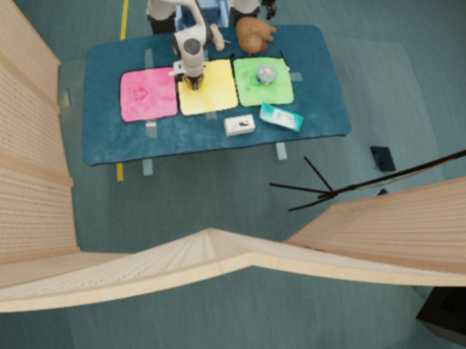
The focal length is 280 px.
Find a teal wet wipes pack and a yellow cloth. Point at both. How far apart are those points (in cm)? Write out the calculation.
Teal wet wipes pack: pixel (267, 114), depth ≈ 131.2 cm
Yellow cloth: pixel (216, 81), depth ≈ 138.0 cm
Gap across the image ≈ 30.4 cm
Depth gap = 138.0 - 131.2 = 6.8 cm
Total distance = sqrt(gap across the image^2 + depth gap^2) = sqrt(30.4^2 + 6.8^2) = 31.2 cm
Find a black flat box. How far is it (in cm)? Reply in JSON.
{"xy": [387, 167], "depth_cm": 204.9}
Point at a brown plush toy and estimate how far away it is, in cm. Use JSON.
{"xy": [253, 35], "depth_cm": 133.9}
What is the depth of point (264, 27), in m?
1.343
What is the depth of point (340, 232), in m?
1.281
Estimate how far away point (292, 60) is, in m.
1.434
